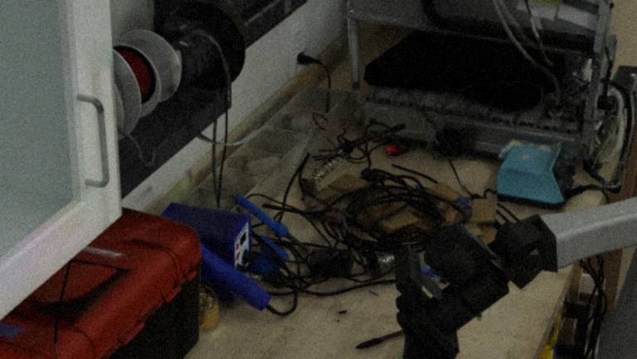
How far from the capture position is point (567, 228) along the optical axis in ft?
5.39

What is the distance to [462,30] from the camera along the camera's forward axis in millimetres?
2763

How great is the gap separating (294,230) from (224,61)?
47.3 cm

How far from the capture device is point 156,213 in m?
2.36

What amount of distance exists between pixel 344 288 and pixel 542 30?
85.1 centimetres

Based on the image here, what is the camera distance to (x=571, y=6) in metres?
2.68

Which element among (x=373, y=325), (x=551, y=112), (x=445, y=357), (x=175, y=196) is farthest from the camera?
(x=551, y=112)

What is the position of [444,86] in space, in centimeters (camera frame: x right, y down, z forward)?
(27.7, -20.4, 271.7)

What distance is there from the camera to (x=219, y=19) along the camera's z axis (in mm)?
2035

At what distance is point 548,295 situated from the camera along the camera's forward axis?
2.22 m

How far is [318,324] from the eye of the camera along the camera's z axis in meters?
2.12

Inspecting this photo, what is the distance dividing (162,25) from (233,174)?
0.40 m

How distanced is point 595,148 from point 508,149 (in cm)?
19.4

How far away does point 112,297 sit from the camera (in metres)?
1.79

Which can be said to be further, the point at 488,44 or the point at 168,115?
the point at 488,44

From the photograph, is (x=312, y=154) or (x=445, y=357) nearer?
(x=445, y=357)

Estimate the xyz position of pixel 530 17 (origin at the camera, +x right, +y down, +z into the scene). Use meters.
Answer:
(0.457, -0.348, 2.663)
